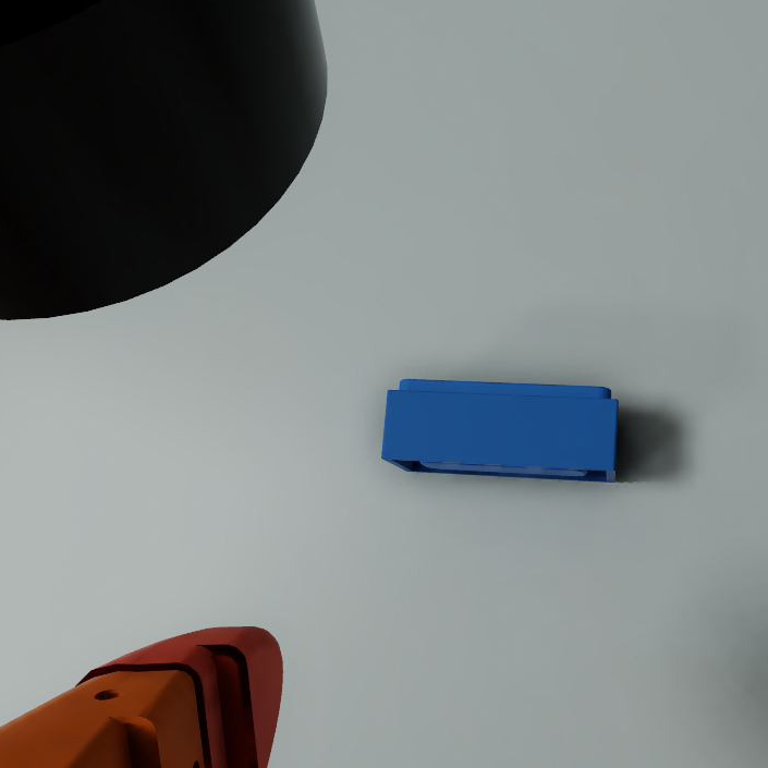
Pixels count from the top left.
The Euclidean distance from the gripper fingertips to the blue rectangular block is 5.5 centimetres.
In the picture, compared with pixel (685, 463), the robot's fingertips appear lower.
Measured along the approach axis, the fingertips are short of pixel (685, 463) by 6.4 centimetres.
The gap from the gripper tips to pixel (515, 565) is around 6.4 centimetres.
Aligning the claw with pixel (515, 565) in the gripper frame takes 0.7 centimetres to the right and 1.7 centimetres down.
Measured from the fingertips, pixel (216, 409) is 8.7 centimetres away.
